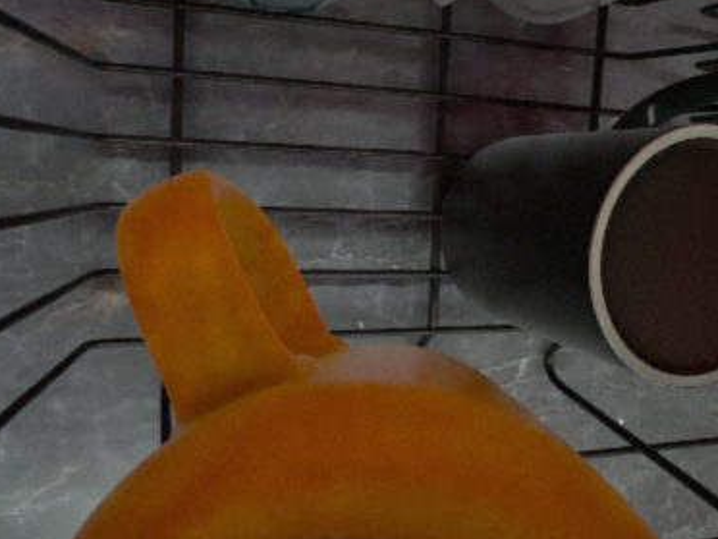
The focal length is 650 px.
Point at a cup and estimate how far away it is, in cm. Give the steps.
Position in the image: (610, 240)
Edges: (591, 131), (677, 387)
Size in pixels = √((677 − 591)² + (387 − 131)²) = 270 px
Physical size ≈ 8.3 cm
Distance = focal length × physical size / size in pixels = 650 × 8.3 / 270 = 20.0 cm
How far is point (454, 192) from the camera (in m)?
0.266
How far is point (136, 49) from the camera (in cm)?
25.9
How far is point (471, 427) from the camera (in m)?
0.067
